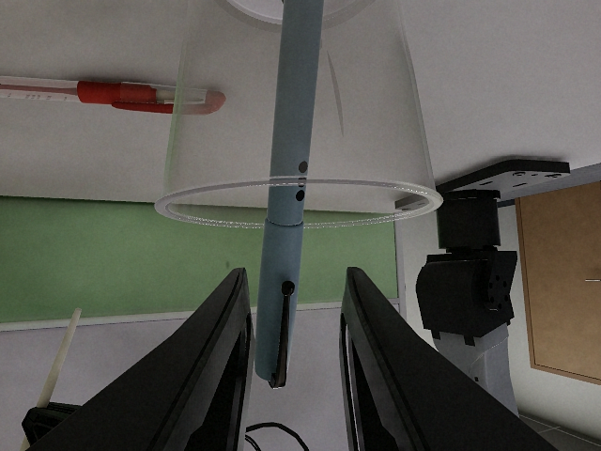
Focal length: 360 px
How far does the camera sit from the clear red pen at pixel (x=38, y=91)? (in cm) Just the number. 16.5
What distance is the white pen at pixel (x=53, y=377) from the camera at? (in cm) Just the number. 26.9
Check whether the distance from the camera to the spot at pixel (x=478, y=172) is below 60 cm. Yes.
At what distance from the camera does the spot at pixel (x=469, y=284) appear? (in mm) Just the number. 342
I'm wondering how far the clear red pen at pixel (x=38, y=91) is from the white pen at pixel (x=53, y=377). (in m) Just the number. 0.212
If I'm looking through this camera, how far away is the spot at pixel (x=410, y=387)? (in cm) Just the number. 5.3
